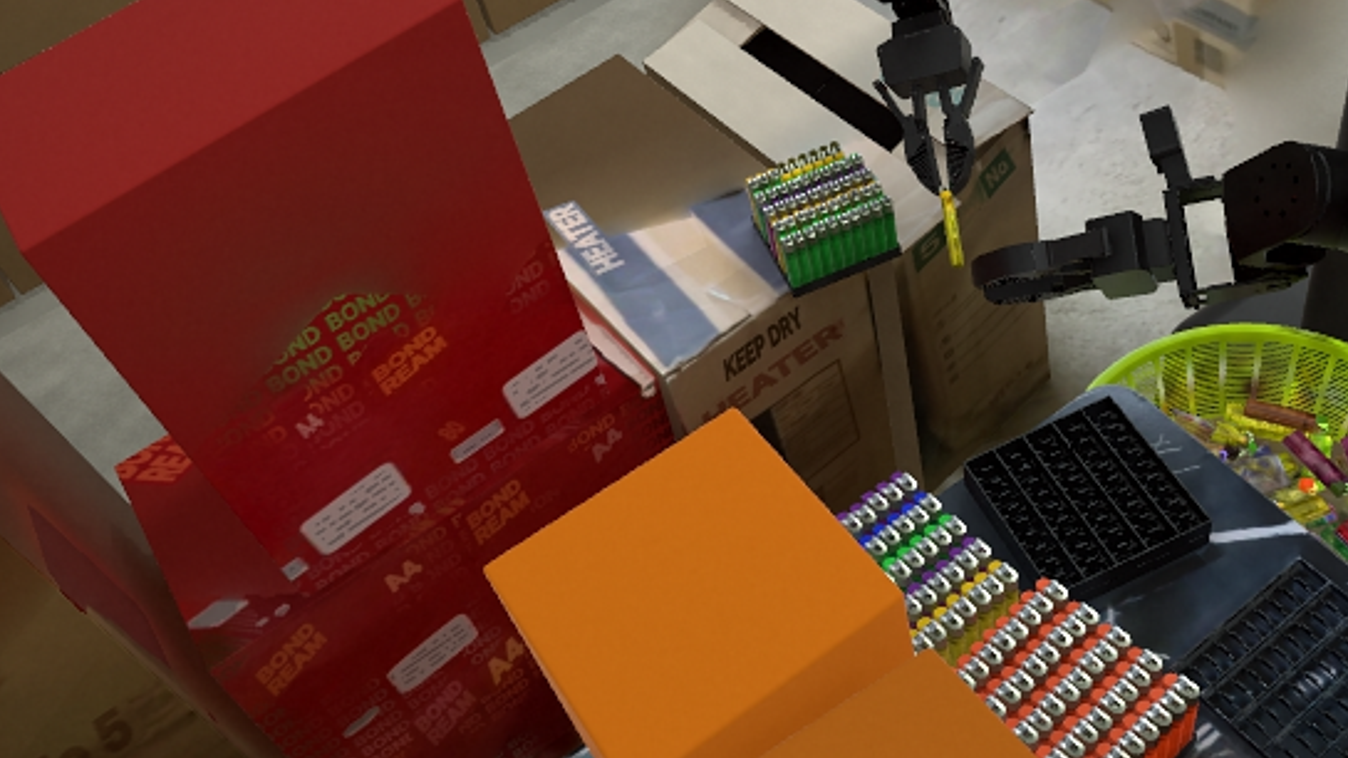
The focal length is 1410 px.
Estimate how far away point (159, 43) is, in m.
1.12
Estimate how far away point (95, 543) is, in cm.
142.3
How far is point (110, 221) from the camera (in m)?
1.01
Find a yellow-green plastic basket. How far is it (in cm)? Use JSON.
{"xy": [1185, 340], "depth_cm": 139.5}
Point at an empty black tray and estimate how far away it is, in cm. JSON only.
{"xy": [1071, 417], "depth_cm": 102.5}
